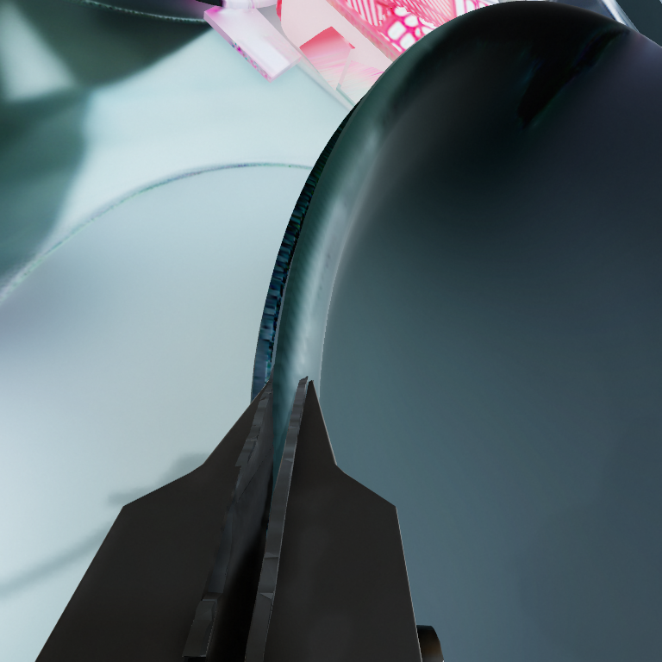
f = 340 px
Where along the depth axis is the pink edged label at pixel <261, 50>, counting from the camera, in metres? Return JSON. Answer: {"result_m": 0.19}
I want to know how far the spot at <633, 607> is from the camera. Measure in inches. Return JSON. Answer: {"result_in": 7}
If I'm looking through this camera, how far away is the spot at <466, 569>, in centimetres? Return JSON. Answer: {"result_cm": 15}
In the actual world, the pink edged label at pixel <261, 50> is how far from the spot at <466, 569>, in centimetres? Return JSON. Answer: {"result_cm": 29}
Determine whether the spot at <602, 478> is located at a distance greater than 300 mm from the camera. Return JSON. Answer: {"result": false}
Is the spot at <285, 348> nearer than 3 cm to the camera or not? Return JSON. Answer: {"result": false}
